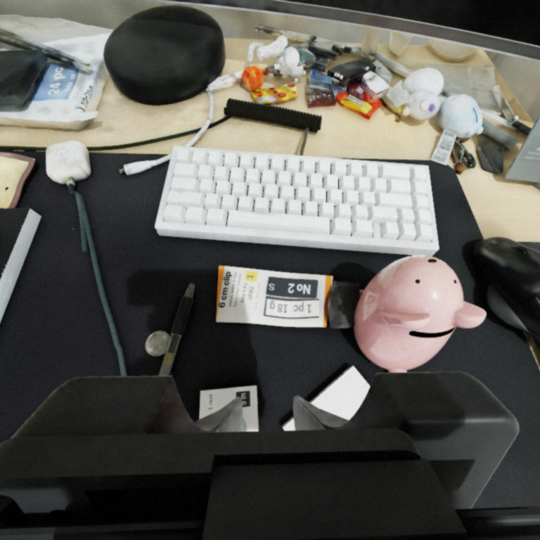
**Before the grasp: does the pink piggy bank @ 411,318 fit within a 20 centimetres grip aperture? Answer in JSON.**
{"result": true}

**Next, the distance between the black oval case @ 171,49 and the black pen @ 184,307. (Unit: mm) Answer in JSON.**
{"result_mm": 399}

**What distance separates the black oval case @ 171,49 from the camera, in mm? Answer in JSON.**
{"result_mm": 382}

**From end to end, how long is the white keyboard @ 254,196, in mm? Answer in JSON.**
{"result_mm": 314}

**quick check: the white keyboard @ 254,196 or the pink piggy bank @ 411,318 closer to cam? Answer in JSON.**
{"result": "pink piggy bank"}

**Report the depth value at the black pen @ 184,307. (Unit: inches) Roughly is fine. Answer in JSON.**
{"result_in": 10}

